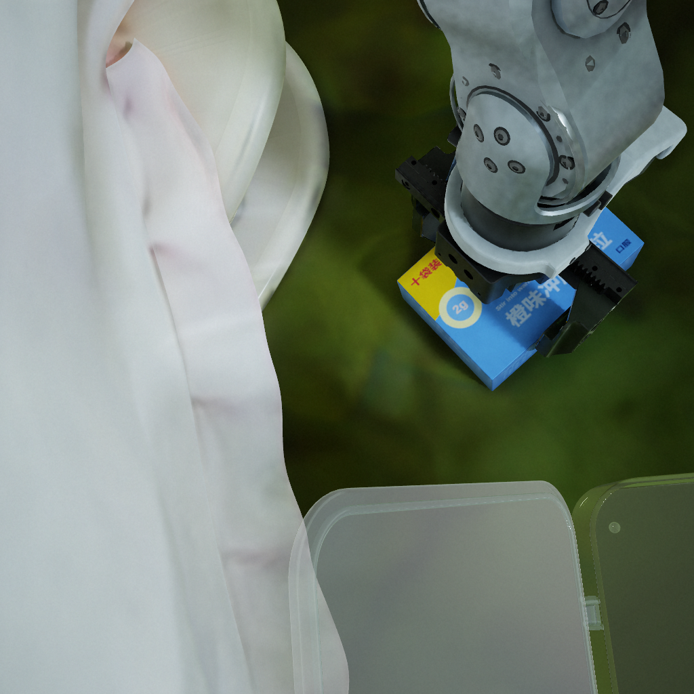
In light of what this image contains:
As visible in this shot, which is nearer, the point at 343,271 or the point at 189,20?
the point at 189,20

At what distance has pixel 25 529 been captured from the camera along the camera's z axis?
204mm

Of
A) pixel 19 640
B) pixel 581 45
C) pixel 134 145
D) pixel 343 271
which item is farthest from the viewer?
pixel 343 271

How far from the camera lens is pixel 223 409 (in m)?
0.352

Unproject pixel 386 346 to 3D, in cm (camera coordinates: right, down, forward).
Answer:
(2.4, 0.0, 45.2)

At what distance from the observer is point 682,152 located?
44.3 cm

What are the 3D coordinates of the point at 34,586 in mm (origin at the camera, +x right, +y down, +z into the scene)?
(-83, 64, 201)

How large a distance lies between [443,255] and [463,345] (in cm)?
7.7

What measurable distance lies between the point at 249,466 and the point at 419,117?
253 millimetres

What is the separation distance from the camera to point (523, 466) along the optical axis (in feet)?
1.390

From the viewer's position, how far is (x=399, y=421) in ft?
1.448

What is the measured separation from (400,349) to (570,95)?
24.6cm

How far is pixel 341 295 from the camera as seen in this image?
463mm

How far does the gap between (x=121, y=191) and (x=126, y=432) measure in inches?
4.74

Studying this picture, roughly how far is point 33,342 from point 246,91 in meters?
0.191

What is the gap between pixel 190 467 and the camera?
0.321 metres

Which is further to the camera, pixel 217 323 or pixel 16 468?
pixel 217 323

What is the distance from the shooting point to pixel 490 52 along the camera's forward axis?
22.0 cm

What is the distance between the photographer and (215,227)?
36.4 cm

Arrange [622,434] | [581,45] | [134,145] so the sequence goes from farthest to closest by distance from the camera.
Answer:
[622,434] → [134,145] → [581,45]

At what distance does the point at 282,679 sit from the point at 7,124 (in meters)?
0.239

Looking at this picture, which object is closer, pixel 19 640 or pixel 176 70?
pixel 19 640

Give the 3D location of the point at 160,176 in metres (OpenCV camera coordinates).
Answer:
(-0.087, -0.080, 0.355)
